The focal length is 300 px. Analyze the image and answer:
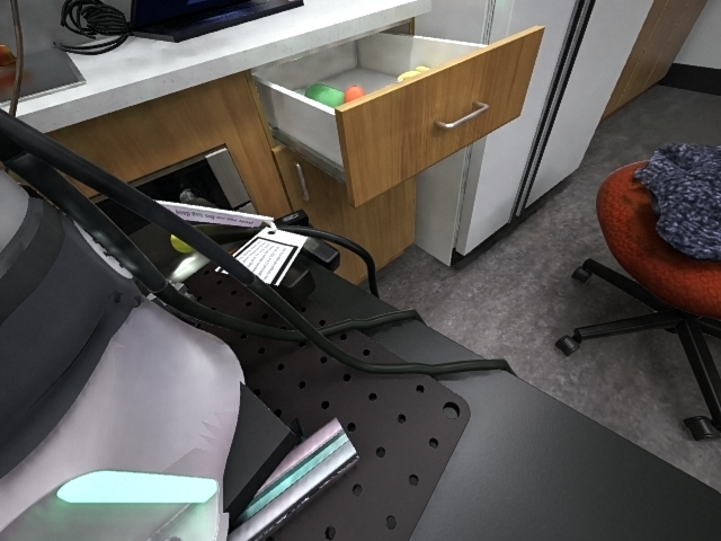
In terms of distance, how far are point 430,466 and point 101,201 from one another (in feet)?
2.113

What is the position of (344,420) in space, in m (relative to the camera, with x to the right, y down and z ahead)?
(-0.012, 0.108, 0.215)

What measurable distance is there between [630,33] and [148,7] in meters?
1.493

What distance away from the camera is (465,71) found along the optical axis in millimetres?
477

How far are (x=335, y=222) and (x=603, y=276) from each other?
3.181ft

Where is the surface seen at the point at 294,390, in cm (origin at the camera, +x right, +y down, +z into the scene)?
(-5.1, 9.3, 23.3)

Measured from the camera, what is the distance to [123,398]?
115 millimetres

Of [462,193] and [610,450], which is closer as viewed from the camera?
[610,450]

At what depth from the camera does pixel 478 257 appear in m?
1.311

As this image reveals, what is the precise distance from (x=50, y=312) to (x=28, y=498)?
2.19 inches

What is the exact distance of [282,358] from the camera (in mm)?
252

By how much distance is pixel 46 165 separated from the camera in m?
0.110

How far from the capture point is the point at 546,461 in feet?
0.645

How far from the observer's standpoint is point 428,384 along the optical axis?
0.225m

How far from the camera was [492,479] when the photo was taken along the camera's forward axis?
0.193 metres

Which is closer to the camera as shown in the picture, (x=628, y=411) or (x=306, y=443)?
(x=306, y=443)

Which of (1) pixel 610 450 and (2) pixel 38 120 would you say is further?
(2) pixel 38 120
